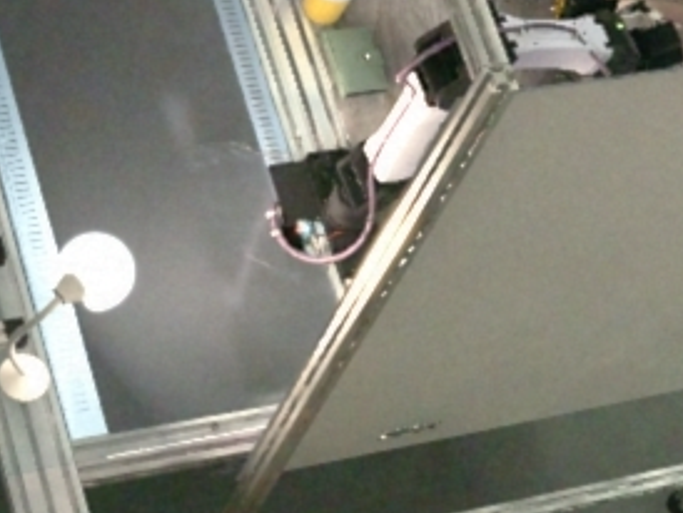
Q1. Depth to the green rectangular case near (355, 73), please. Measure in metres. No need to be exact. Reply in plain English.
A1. Depth: 3.4 meters.

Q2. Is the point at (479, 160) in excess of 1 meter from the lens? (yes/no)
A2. yes

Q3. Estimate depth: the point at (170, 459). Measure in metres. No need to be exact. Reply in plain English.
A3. 3.1 meters.

